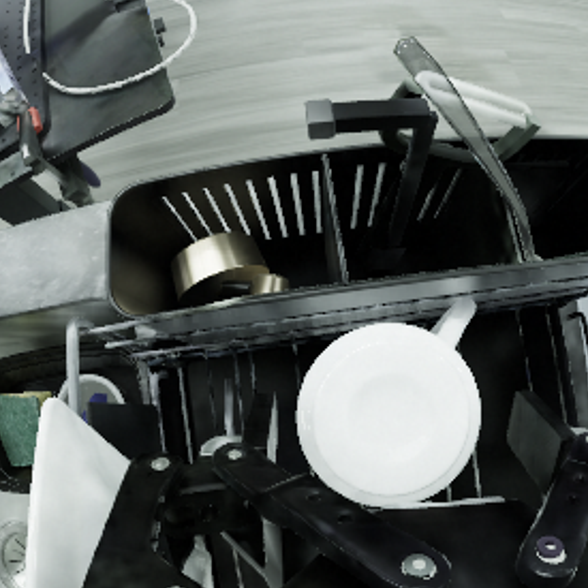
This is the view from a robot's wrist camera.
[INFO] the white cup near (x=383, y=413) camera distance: 149 mm
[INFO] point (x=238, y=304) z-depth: 168 mm
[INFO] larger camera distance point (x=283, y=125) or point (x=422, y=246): Point (x=283, y=125)
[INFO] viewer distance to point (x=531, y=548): 64 mm
